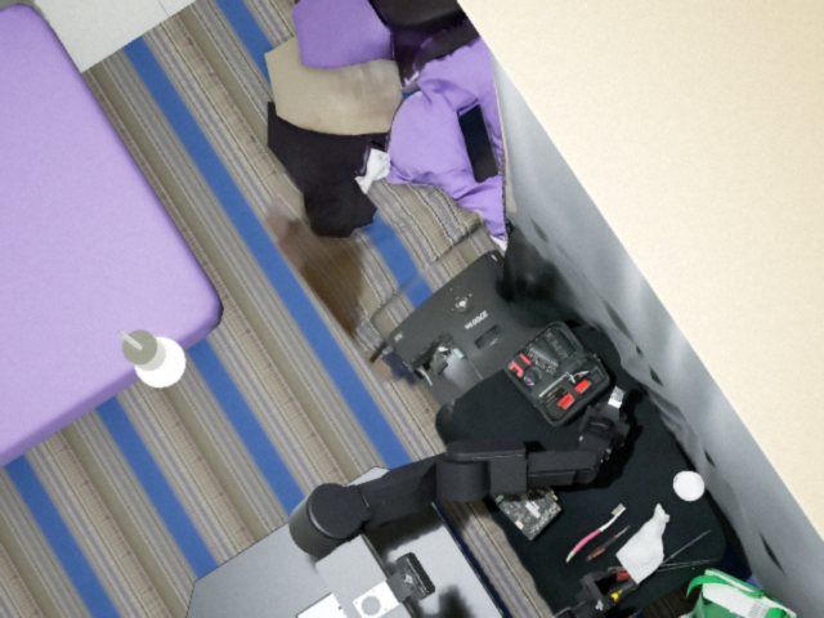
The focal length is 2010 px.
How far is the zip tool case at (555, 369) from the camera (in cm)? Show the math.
Real span ≈ 20.1 cm
Edge pixels: (530, 340), (586, 405)
Span in the image = √((586 − 530)² + (405 − 340)²) = 86 px
Depth = focal length × real span ÷ span in the image = 2010 × 20.1 ÷ 86 = 469.8 cm
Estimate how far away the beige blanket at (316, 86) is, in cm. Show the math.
Real span ≈ 32.8 cm
Edge pixels: (269, 74), (397, 107)
Span in the image = √((397 − 269)² + (107 − 74)²) = 132 px
Depth = focal length × real span ÷ span in the image = 2010 × 32.8 ÷ 132 = 499.5 cm
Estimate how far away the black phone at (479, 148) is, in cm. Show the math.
Real span ≈ 17.1 cm
Edge pixels: (468, 110), (489, 178)
Span in the image = √((489 − 468)² + (178 − 110)²) = 71 px
Depth = focal length × real span ÷ span in the image = 2010 × 17.1 ÷ 71 = 484.1 cm
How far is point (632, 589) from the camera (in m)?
4.397
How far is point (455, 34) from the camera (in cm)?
484.4
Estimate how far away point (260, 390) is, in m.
4.828
